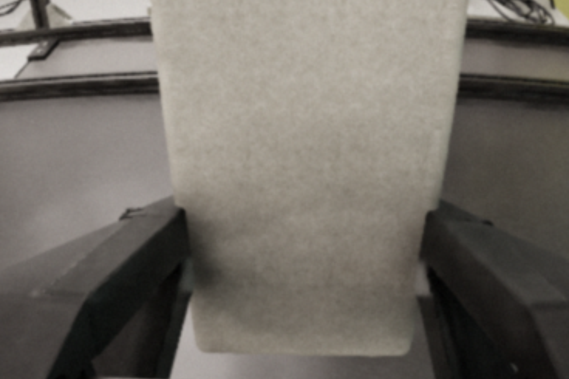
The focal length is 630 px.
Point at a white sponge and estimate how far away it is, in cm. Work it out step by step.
Pixel: (291, 126)
Opposite edges: (165, 132), (449, 138)
Span in pixels = sqrt((449 - 165)**2 + (138 - 132)**2) = 284 px
Real span ~ 5.7 cm
Depth = focal length * real span / span in pixels = 630 * 5.7 / 284 = 12.6 cm
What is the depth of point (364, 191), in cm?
12.9
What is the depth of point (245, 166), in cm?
12.6
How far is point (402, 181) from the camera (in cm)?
12.7
